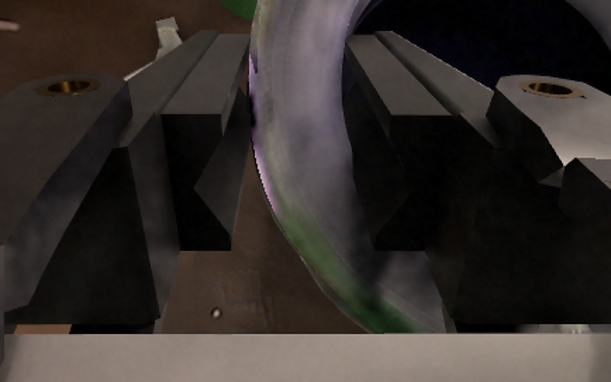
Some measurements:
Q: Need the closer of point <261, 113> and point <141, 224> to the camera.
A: point <141, 224>
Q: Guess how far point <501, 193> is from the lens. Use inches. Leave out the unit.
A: 1.7
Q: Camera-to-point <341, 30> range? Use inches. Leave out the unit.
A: 3.4
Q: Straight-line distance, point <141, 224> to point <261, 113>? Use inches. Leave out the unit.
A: 1.6
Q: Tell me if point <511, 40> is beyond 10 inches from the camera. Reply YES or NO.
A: NO.
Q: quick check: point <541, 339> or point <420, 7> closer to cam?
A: point <541, 339>
